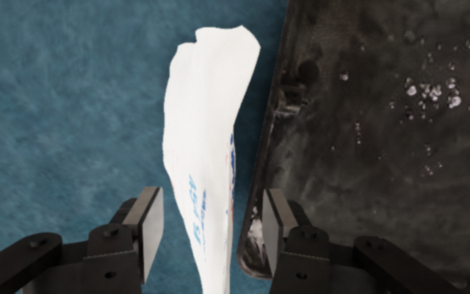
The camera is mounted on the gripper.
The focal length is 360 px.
From the TCP, which is closer: the surface at (84, 231) or the white sugar bag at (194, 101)? Answer in a sentence. Among the surface at (84, 231) and the white sugar bag, the end effector's fingertips are closer to the white sugar bag.
The surface at (455, 23) vs. the surface at (76, 18) — which is nearer the gripper? Answer in a sentence. The fingertips lie closer to one of the surface at (455, 23) and the surface at (76, 18): the surface at (76, 18).
